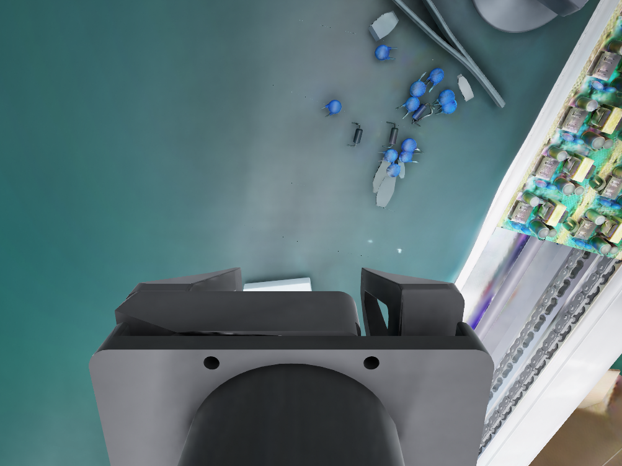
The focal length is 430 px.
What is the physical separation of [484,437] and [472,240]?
22.2cm

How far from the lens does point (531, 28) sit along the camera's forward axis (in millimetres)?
215

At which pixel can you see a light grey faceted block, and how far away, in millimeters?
(377,32), 214 millimeters

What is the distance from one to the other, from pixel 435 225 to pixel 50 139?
0.23m

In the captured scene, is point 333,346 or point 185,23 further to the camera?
point 185,23

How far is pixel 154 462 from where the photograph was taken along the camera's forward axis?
0.390 ft

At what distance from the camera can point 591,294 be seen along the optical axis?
0.32m

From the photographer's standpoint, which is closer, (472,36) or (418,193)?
(472,36)

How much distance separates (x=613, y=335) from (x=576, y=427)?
750 millimetres

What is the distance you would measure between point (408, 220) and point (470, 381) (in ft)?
0.55

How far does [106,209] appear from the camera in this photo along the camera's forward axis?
0.864ft

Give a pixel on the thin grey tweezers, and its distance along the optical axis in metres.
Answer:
(500, 102), 0.227 metres

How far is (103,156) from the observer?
0.812 ft

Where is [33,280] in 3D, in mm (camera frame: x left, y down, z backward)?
(186, 32, -288)

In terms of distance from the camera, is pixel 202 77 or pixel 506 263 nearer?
pixel 202 77

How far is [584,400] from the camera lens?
0.87m

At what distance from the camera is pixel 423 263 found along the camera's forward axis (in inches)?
11.14

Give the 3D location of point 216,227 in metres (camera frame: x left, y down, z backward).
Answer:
(0.059, -0.004, -0.270)

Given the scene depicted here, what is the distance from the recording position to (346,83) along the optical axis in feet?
0.75
